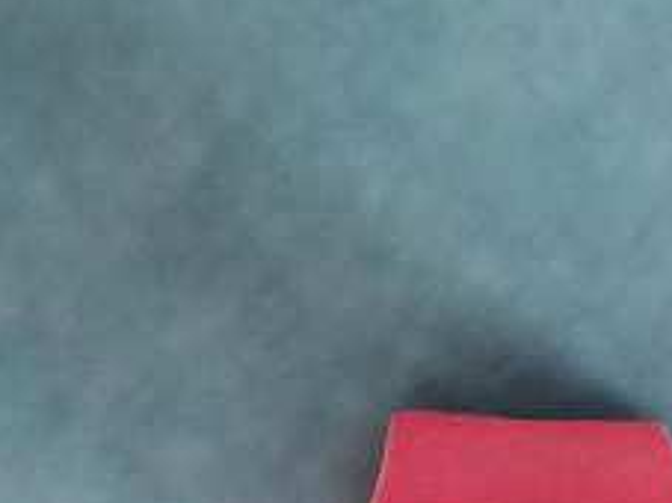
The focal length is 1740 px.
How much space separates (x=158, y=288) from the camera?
0.199 meters

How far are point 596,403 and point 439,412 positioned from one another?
0.018 m

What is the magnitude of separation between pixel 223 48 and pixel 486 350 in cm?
4.5

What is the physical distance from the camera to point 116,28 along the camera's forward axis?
19.4 centimetres

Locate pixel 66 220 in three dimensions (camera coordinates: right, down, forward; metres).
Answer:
(-0.030, -0.004, 0.198)

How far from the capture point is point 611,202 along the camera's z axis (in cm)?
19.2

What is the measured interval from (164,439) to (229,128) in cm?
3.6

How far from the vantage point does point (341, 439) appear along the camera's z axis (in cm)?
19.9

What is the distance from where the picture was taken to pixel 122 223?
0.198 meters

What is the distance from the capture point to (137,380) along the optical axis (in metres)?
0.201

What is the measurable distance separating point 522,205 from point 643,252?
15 millimetres

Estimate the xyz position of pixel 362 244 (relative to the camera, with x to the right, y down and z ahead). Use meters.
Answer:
(0.003, -0.001, 0.195)

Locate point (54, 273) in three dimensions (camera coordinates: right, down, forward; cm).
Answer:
(-3.1, 0.2, 20.0)

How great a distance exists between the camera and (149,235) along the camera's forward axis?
19.8 centimetres

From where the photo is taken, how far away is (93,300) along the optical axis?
0.200 meters

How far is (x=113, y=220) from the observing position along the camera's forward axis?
19.8 cm
